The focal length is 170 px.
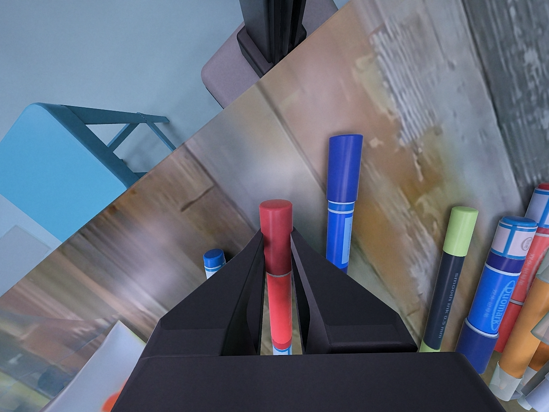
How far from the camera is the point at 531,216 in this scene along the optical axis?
12.1 cm

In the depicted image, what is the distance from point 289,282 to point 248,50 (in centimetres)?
61.3

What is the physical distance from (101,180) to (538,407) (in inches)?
27.83

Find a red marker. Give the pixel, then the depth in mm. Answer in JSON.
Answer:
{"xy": [280, 280], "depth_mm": 107}

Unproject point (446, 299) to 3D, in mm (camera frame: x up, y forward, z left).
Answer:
(-76, 137, -140)

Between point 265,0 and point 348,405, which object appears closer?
point 348,405

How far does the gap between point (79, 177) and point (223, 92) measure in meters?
0.469

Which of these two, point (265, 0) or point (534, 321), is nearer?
point (534, 321)

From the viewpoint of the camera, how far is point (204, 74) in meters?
0.565

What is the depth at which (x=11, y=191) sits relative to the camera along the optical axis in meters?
0.420

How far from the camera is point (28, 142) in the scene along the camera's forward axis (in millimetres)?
386

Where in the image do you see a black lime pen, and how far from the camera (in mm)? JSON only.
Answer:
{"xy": [438, 313], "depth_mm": 143}

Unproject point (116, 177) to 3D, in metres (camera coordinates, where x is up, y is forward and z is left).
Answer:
(0.070, 0.410, 0.387)

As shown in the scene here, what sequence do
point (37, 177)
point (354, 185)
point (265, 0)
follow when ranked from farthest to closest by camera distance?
point (37, 177) > point (265, 0) > point (354, 185)

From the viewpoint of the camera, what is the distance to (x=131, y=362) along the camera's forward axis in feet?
0.500

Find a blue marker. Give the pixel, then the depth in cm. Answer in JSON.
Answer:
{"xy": [507, 246], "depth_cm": 12.2}

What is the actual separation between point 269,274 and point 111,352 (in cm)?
16.5

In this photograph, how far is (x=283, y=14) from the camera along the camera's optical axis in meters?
0.347

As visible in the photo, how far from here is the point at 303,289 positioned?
0.300 ft

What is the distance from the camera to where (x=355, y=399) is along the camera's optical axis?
30mm
